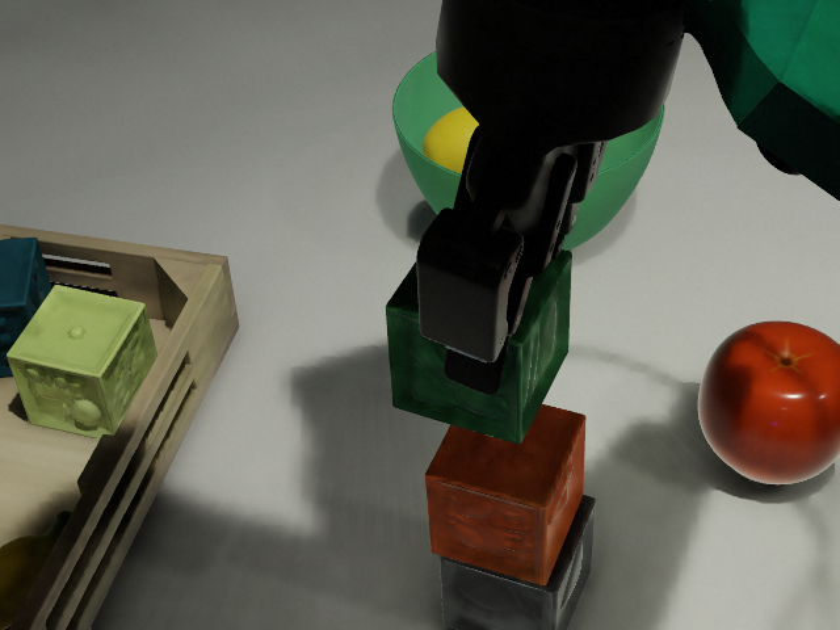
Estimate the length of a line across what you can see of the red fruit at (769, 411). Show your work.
Physical span ≈ 7.8 cm
Edge pixels: (769, 321), (769, 484)
Span in the image = 484 − 321 = 163 px
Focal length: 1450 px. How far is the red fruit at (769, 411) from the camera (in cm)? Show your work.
Distance from the camera = focal length × physical span / span in the image = 1450 × 7.8 / 163 = 69.4 cm
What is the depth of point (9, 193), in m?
0.915
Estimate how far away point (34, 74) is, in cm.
101.2
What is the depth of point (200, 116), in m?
0.967
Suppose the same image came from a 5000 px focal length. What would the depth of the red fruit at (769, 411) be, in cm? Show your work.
Distance from the camera = focal length × physical span / span in the image = 5000 × 7.8 / 163 = 239.3 cm
